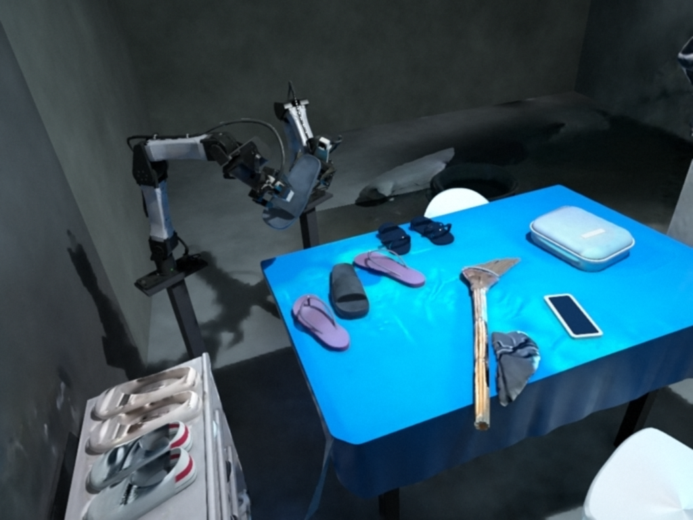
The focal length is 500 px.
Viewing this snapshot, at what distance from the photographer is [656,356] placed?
132.7 centimetres

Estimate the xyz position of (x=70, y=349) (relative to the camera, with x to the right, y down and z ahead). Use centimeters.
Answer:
(-85.3, 27.5, 153.0)

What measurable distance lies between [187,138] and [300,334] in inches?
24.18

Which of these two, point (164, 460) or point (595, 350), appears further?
point (595, 350)

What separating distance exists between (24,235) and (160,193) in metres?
0.379

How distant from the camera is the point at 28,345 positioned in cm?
126.9

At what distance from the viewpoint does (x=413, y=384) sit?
1206mm

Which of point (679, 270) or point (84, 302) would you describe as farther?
point (84, 302)

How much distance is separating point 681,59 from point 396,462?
4.667ft

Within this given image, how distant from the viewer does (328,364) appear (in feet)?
4.200

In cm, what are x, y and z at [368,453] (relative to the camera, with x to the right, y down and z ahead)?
(4.9, 43.3, 110.9)

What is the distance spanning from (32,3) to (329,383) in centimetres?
181.4

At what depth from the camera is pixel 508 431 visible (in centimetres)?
126.6

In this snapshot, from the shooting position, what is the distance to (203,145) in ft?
4.298

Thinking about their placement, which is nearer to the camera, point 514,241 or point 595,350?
point 595,350

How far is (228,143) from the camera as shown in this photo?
1316 millimetres

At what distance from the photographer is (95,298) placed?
1.869 metres
